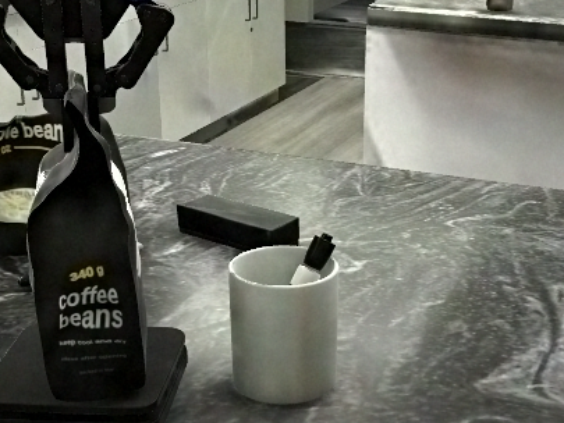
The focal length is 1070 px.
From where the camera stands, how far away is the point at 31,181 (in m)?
1.047

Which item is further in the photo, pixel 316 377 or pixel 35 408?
pixel 316 377

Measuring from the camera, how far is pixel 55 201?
0.704 meters

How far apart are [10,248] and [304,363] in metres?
0.410

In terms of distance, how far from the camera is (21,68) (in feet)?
2.335

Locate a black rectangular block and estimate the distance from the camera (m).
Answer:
[229, 219], 1.077 m

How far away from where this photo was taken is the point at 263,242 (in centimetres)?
105.6

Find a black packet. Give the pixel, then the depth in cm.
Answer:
[103,273], 71.6 cm

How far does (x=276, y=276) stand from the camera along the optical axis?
32.72 inches

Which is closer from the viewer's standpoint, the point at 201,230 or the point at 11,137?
the point at 11,137

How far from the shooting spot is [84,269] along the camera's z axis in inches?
27.98

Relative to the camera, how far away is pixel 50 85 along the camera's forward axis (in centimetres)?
71.8

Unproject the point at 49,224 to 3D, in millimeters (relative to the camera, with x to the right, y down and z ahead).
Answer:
(-150, 9, 705)

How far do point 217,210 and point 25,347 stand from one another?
0.325 metres

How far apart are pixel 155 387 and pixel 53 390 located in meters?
0.069

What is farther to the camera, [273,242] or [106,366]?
[273,242]

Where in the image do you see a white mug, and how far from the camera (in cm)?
(290, 363), 77.2 cm

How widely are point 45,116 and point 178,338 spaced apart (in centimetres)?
30.7

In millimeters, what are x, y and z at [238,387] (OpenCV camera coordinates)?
(-33, 132, 801)

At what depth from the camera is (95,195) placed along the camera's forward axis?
0.713 metres
